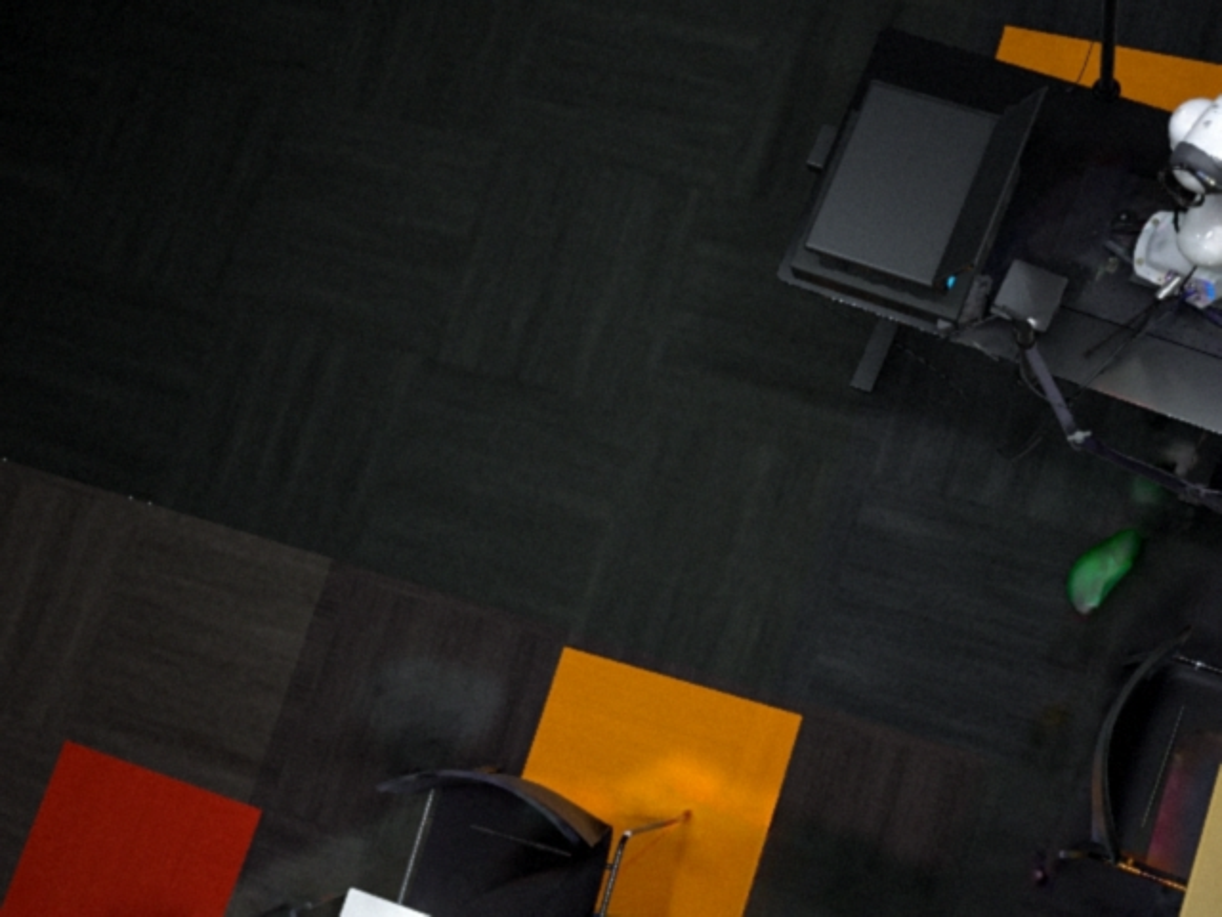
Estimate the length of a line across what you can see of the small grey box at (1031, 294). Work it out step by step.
Physical size ≈ 12.4 cm
Opposite edges: (1002, 281), (1059, 308)
Size in pixels = √((1059 − 1002)² + (308 − 281)²) = 63 px
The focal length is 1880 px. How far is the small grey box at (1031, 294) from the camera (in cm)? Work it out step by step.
Distance = focal length × physical size ÷ size in pixels = 1880 × 12.4 ÷ 63 = 370.0 cm
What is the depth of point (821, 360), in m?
4.693
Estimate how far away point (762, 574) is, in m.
4.601
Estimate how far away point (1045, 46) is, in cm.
474.7
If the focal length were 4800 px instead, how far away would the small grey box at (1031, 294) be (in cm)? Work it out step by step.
Distance = focal length × physical size ÷ size in pixels = 4800 × 12.4 ÷ 63 = 944.8 cm
